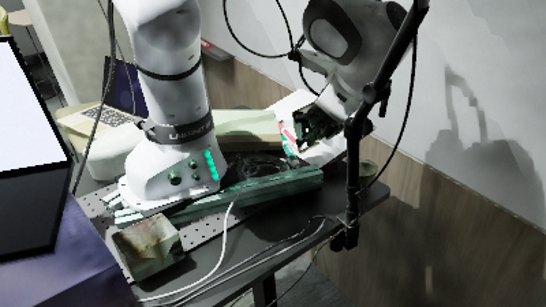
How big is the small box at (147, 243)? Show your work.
True span ≈ 9.4 cm
Endpoints: (137, 222), (161, 270)
Apparent span = √((161 - 137)² + (270 - 222)²) = 54 px
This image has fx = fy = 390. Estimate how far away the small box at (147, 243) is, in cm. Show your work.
Distance = focal length · true span / apparent span = 390 · 9.4 / 54 = 67.9 cm
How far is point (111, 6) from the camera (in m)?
0.723
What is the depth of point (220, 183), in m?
0.816
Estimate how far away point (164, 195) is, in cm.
77.5
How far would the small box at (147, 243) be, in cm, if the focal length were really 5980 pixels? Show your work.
Distance = focal length · true span / apparent span = 5980 · 9.4 / 54 = 1041.0 cm
